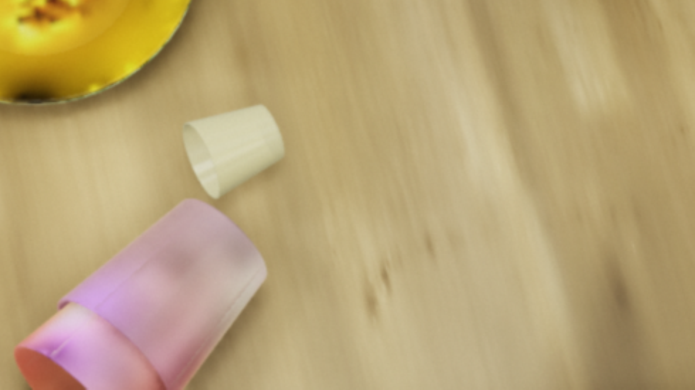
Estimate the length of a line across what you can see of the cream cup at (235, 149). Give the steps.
Physical size ≈ 3.6 cm
Opposite edges: (218, 115), (250, 178)
Size in pixels = √((250 − 218)² + (178 − 115)²) = 71 px
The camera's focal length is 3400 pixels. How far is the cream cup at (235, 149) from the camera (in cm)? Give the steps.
Distance = focal length × physical size ÷ size in pixels = 3400 × 3.6 ÷ 71 = 172.4 cm
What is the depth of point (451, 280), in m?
1.725
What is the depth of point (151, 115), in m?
1.761
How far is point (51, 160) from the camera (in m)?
1.753
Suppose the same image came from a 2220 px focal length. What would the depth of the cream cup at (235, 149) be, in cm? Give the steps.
Distance = focal length × physical size ÷ size in pixels = 2220 × 3.6 ÷ 71 = 112.6 cm
